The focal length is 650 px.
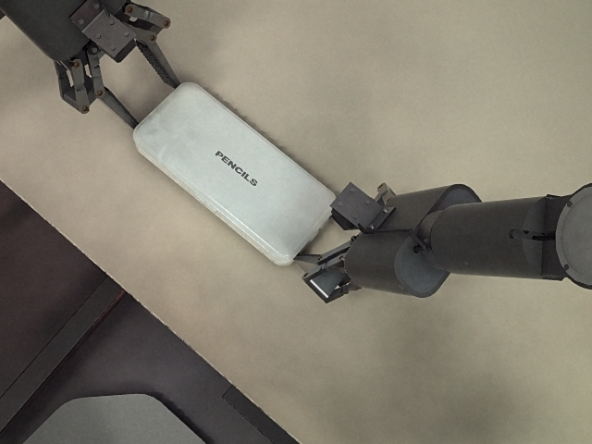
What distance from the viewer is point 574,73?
74.3 cm

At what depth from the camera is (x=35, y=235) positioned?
55.81 inches

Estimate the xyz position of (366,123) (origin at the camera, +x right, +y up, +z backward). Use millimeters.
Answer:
(76, 106, -701)

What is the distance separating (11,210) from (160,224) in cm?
91.9

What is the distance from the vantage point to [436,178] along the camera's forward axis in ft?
2.253

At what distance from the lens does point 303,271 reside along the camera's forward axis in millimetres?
643

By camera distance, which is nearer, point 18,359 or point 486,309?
point 486,309

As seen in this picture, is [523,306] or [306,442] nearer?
[306,442]

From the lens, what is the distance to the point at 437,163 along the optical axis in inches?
27.26

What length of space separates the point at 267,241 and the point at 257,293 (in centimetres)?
5.2

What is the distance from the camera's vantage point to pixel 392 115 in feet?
2.317

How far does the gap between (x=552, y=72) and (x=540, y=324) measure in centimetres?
29.4

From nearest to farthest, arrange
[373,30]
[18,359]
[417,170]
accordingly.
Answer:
[417,170] < [373,30] < [18,359]

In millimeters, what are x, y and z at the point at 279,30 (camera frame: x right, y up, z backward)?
(-18, 214, -729)

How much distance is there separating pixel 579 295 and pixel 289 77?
0.380m

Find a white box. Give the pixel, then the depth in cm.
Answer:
(199, 125), 64.9 cm

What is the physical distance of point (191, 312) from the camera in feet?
2.040

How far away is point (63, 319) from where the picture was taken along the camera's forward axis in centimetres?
136.6
